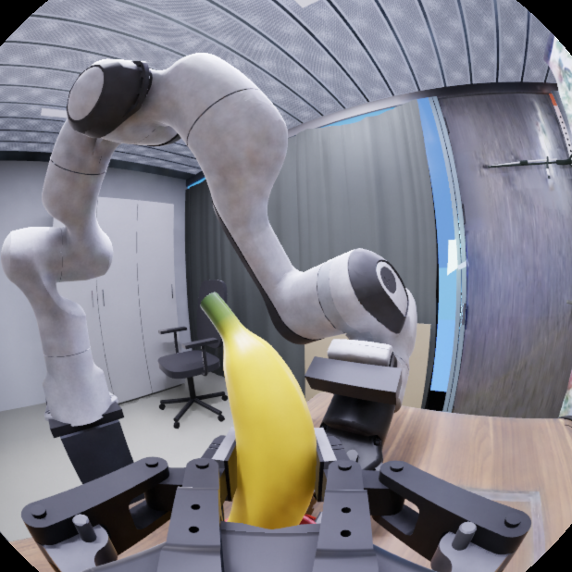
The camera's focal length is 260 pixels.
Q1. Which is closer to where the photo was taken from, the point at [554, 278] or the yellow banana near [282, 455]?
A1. the yellow banana near [282, 455]

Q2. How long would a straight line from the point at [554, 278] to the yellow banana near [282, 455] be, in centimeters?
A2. about 178.9 centimeters

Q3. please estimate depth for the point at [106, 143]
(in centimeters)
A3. about 27.2 centimeters

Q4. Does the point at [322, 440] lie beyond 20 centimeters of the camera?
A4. no

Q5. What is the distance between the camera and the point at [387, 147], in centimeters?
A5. about 145.8 centimeters

